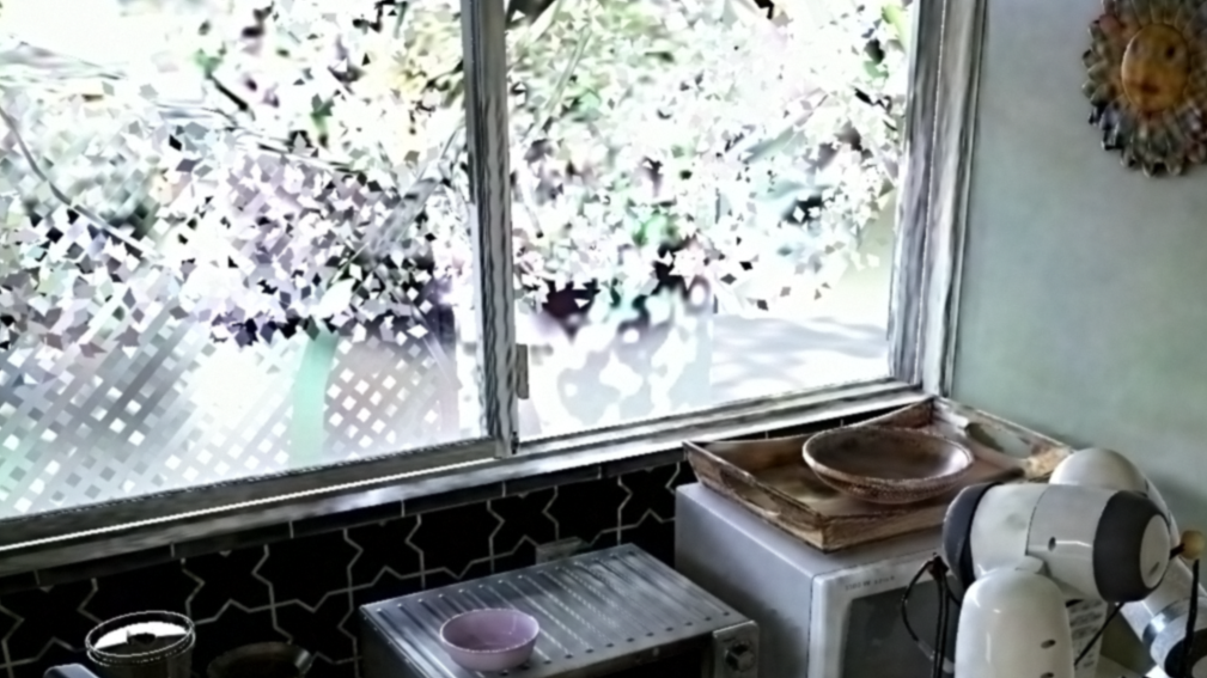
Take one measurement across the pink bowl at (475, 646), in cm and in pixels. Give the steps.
Physical span ≈ 10.6 cm
Edges: (443, 640), (535, 640)
Span in pixels = 535 − 443 = 92 px
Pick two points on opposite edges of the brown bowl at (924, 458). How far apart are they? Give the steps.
Physical span ≈ 23.7 cm
Edges: (808, 464), (973, 464)
Span in pixels = 973 − 808 = 165 px
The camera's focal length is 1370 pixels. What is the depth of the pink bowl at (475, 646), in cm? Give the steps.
Distance from the camera = focal length × physical span / span in pixels = 1370 × 10.6 / 92 = 157.8 cm
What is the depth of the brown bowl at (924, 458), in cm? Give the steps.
Distance from the camera = focal length × physical span / span in pixels = 1370 × 23.7 / 165 = 196.8 cm
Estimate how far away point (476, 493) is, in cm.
196.9
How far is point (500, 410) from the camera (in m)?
2.03
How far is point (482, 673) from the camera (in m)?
1.61
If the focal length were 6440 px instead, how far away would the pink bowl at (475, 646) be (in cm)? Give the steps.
Distance from the camera = focal length × physical span / span in pixels = 6440 × 10.6 / 92 = 742.0 cm
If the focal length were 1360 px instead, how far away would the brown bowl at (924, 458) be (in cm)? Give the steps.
Distance from the camera = focal length × physical span / span in pixels = 1360 × 23.7 / 165 = 195.3 cm
